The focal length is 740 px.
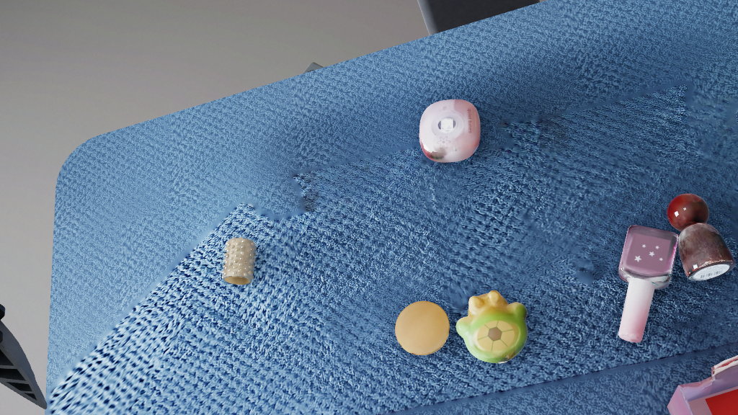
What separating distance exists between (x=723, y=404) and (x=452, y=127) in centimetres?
27.2

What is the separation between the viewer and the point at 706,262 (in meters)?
0.48

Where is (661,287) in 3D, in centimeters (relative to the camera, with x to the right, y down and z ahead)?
(20.1, 5.5, 50.8)

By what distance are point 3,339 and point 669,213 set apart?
0.43 m

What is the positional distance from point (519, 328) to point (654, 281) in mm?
96

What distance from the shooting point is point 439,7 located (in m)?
0.74

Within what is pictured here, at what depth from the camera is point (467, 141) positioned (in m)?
0.58

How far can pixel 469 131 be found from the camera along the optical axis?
0.58 metres

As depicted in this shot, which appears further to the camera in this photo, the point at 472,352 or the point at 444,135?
the point at 444,135

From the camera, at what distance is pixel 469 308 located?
52.7 cm

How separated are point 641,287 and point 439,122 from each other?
0.20 m

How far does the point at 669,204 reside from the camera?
1.693ft

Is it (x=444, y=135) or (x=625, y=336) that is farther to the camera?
(x=444, y=135)

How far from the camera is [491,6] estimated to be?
75.4 centimetres

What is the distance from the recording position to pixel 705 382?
17.56 inches

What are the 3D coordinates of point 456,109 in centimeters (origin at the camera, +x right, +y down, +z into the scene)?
(7.0, -7.9, 59.4)

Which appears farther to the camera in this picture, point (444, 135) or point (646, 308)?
point (444, 135)

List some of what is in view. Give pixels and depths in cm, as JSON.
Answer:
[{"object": "reddish-brown bottle", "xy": [705, 249], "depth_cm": 48.6}, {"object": "pink rounded block", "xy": [439, 128], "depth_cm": 58.9}, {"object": "gold studded cylinder", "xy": [242, 253], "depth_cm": 59.6}, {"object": "orange half-dome", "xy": [423, 325], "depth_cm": 53.3}, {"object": "purple nail polish bottle", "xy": [654, 253], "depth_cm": 50.6}]
